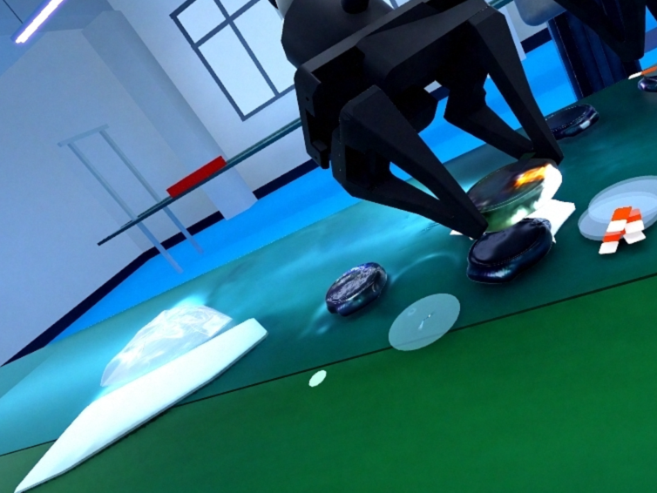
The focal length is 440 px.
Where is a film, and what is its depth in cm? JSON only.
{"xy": [422, 323], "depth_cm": 23.8}
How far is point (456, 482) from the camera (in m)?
0.15
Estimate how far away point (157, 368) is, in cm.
39.6
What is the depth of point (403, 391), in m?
0.21
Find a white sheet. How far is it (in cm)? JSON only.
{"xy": [168, 389], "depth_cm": 34.1}
